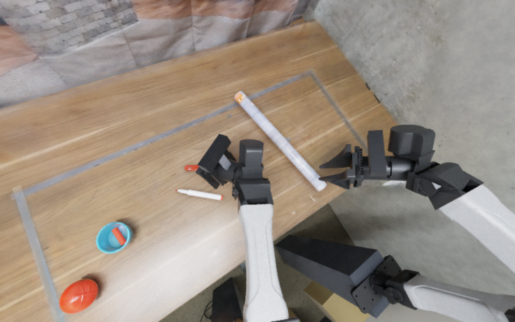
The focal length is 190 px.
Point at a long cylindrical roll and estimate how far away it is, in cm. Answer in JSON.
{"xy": [241, 100], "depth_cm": 69.4}
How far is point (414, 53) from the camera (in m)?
0.696
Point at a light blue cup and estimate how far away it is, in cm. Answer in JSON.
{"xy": [105, 239], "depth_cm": 51.0}
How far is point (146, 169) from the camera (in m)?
0.594
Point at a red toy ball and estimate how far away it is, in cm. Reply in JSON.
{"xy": [80, 300], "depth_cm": 42.8}
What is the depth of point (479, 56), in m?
0.570
